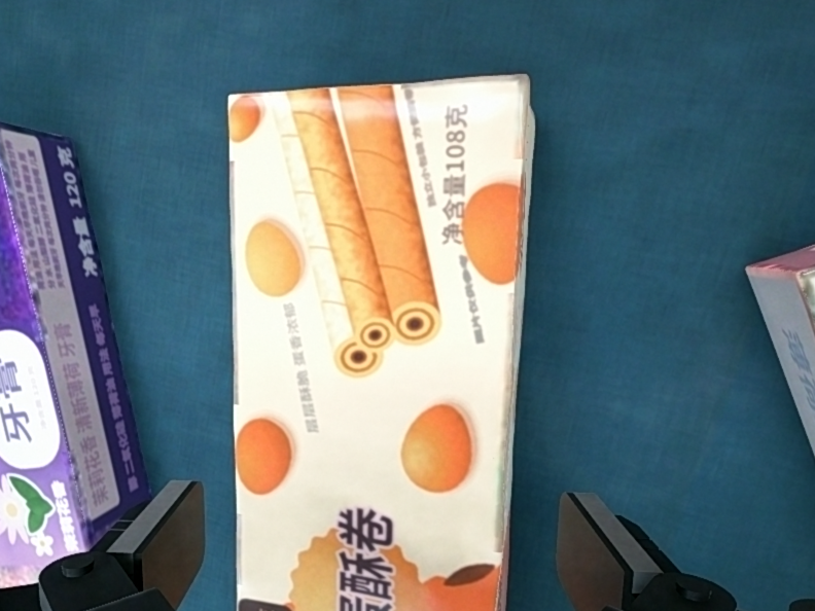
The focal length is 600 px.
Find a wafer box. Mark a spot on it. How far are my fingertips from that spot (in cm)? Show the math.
Where the fingertips would meet: pixel (378, 513), depth ≈ 14.9 cm
Wafer box: pixel (335, 533), depth ≈ 19.3 cm
Forward = object depth - fingertip depth = 19.3 - 14.9 = 4.4 cm
Right of the fingertips ≈ -1.2 cm
Down from the fingertips ≈ 1.9 cm
Distance = sqrt(forward^2 + right^2 + down^2) = sqrt(4.4^2 + (-1.2)^2 + 1.9^2) = 4.9 cm
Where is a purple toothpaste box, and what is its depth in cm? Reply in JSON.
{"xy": [72, 403], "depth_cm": 23.9}
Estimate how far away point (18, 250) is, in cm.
22.7
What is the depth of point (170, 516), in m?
0.122
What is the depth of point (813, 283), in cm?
15.3
